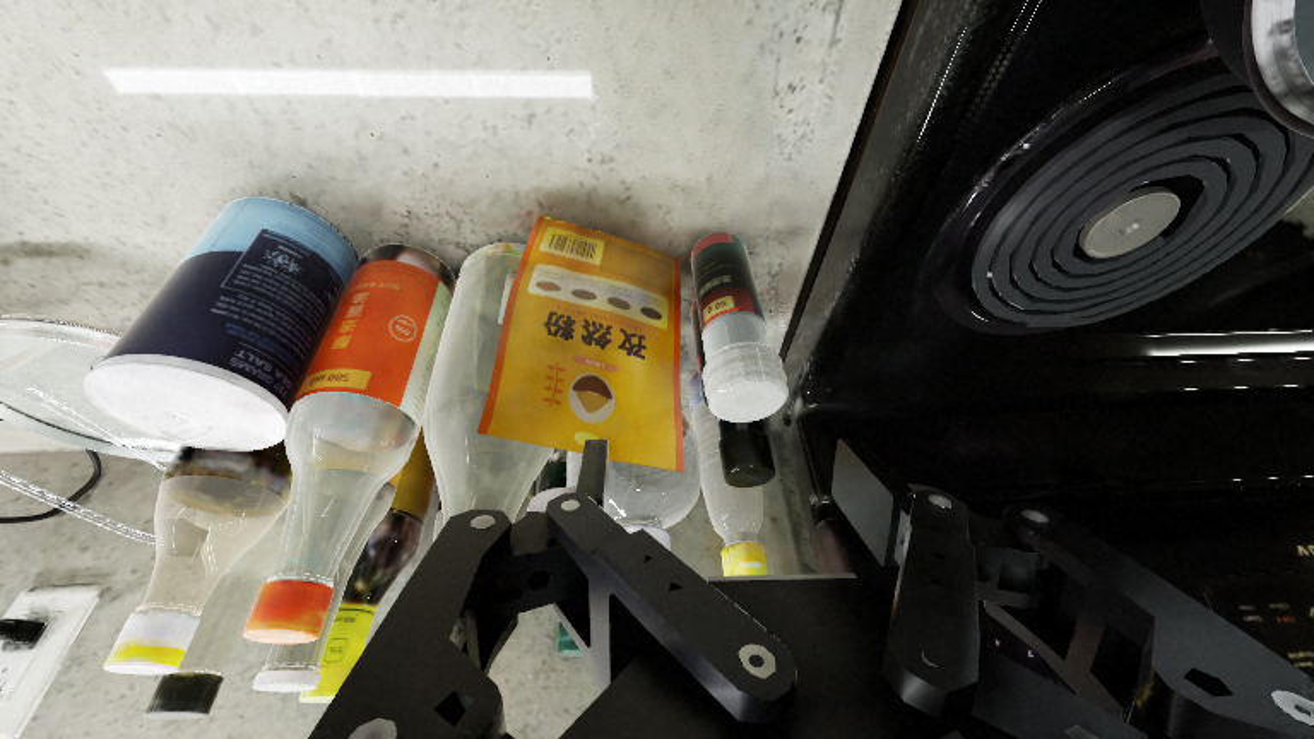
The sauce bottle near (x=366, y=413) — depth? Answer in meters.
0.274 meters

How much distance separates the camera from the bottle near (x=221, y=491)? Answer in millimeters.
292 millimeters

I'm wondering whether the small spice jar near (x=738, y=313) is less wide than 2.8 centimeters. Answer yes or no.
no

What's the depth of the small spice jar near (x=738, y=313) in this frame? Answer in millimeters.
310 millimeters

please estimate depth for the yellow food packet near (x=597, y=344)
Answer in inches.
12.1 inches

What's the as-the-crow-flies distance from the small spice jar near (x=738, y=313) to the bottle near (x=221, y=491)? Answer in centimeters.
32.6 centimeters

